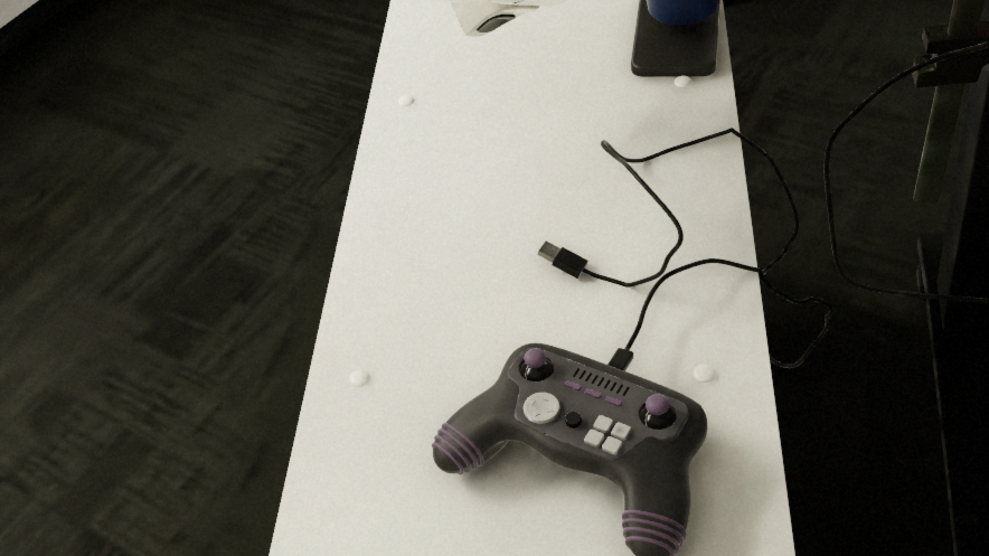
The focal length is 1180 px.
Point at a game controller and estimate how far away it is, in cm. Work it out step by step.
Position in the image: (658, 427)
Endpoints: (480, 394), (690, 490)
Size in the image = √((690 − 480)² + (490 − 394)²) = 231 px
True size ≈ 13.2 cm
Distance = focal length × true size ÷ size in the image = 1180 × 13.2 ÷ 231 = 67.4 cm
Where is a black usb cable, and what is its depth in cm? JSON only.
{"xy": [554, 254], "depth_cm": 80.9}
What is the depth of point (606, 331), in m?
0.770
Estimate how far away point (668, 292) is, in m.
0.786
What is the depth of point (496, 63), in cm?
100.3
